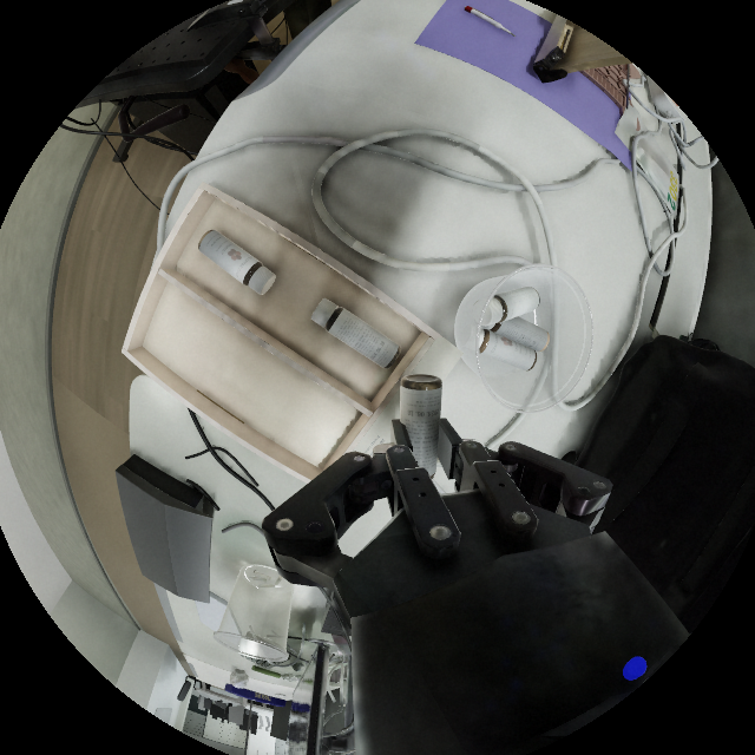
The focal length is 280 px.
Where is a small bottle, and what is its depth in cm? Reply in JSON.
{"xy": [329, 313], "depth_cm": 21.5}
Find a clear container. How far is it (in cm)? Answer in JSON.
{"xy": [257, 623], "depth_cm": 24.1}
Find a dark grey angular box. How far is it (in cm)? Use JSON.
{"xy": [171, 560], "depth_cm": 27.5}
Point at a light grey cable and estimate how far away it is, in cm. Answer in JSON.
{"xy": [319, 138], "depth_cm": 18.2}
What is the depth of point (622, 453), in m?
0.235
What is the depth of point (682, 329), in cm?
26.5
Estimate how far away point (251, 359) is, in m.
0.241
